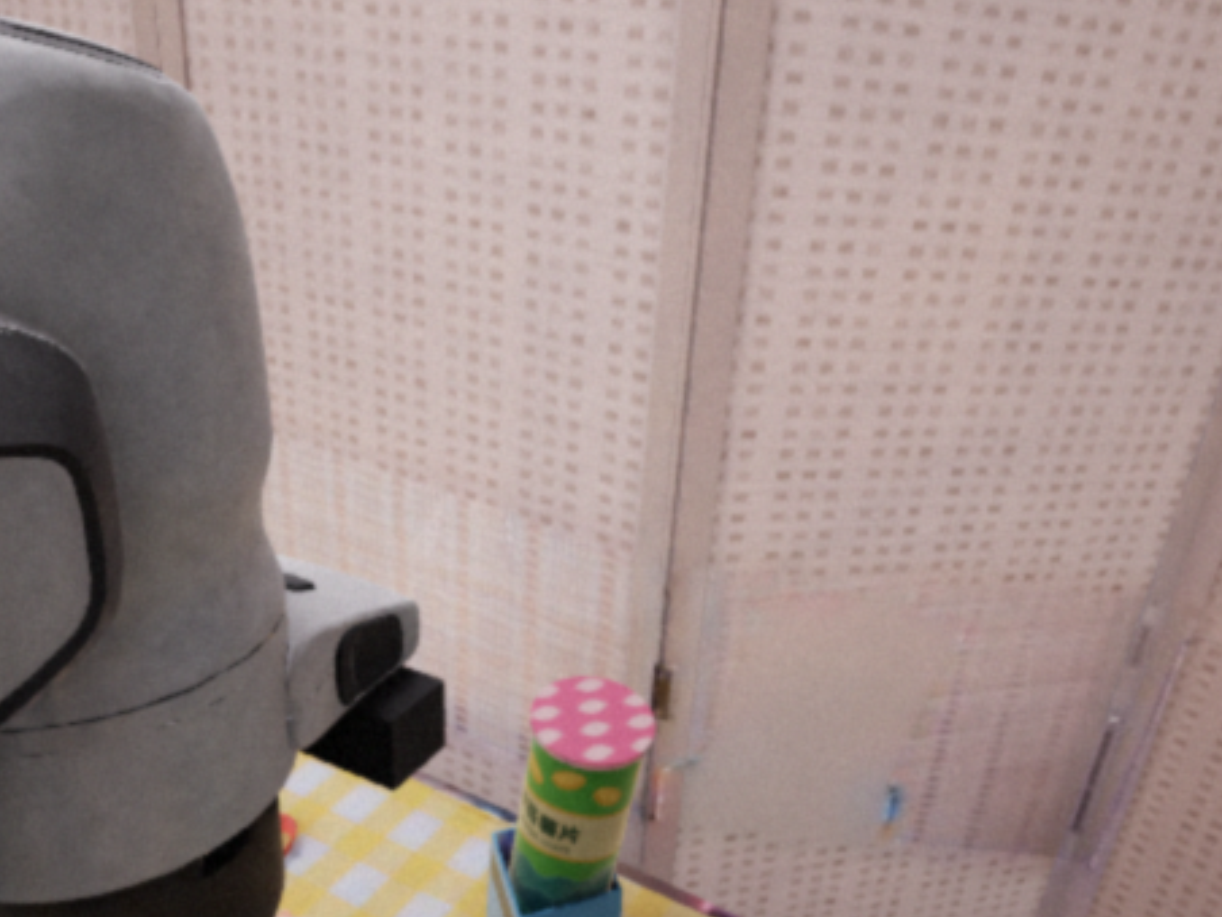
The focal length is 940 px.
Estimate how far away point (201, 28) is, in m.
0.75
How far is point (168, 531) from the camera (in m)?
0.19
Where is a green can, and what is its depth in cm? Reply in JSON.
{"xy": [585, 831], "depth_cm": 53.4}
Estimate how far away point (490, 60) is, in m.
0.64
